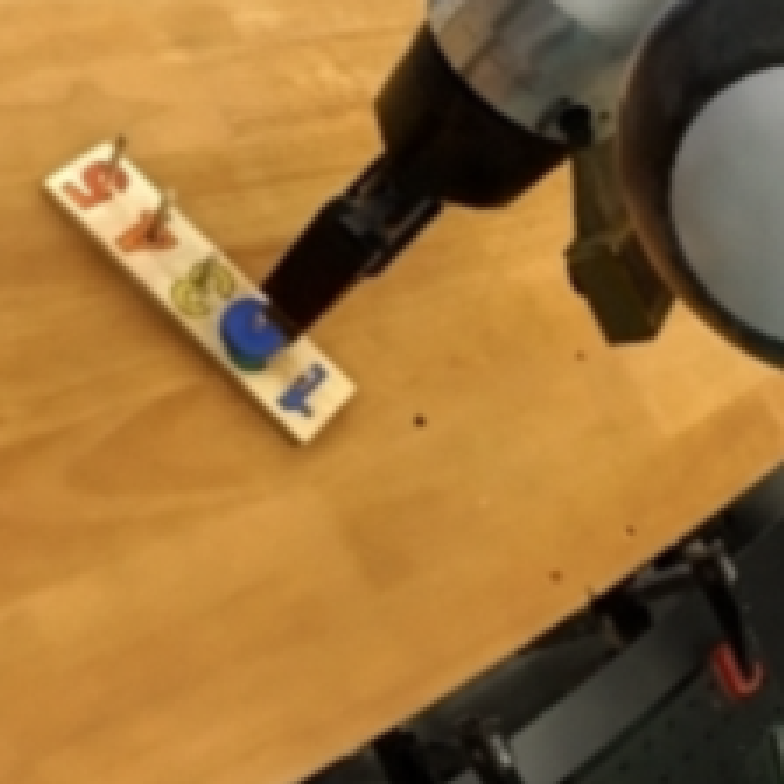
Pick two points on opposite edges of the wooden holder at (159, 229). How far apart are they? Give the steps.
Physical span ≈ 21.5 cm
Opposite edges: (79, 158), (334, 412)
Span in pixels = √((334 - 79)² + (412 - 158)²) = 360 px
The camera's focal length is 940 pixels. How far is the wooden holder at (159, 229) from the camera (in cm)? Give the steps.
Distance = focal length · physical span / span in pixels = 940 · 21.5 / 360 = 56.1 cm
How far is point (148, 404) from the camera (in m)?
0.511
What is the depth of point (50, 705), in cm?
42.4
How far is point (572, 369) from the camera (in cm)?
65.3
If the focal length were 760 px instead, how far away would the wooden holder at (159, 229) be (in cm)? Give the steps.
Distance = focal length · physical span / span in pixels = 760 · 21.5 / 360 = 45.4 cm
